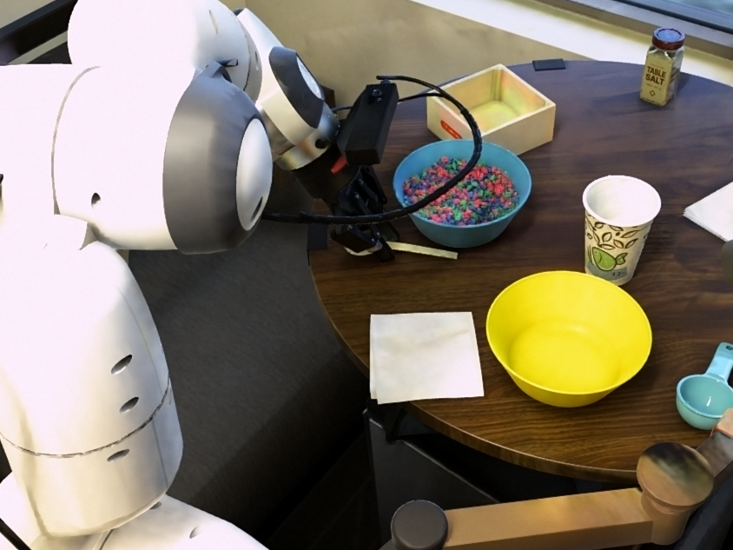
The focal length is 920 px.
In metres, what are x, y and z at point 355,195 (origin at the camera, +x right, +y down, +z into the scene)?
(-0.013, -0.094, 1.102)

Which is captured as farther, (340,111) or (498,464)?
(340,111)

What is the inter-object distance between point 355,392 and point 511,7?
917mm

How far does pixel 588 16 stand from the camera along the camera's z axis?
6.366 feet

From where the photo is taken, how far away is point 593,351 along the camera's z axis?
1040 millimetres

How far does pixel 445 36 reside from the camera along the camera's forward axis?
2.053 meters

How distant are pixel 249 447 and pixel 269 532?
34.4cm

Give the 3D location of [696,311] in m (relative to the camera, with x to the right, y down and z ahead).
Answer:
(0.390, 0.043, 1.080)

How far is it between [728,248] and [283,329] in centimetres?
145.2

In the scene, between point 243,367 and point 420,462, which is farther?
point 243,367

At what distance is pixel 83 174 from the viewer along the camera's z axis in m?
0.527

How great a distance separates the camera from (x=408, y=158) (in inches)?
47.62

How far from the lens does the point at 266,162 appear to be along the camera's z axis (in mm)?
560

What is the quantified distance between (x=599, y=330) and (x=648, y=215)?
15.3 cm

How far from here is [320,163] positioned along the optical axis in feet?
3.461

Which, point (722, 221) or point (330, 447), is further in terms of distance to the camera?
point (330, 447)

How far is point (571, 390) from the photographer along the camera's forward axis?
39.51 inches
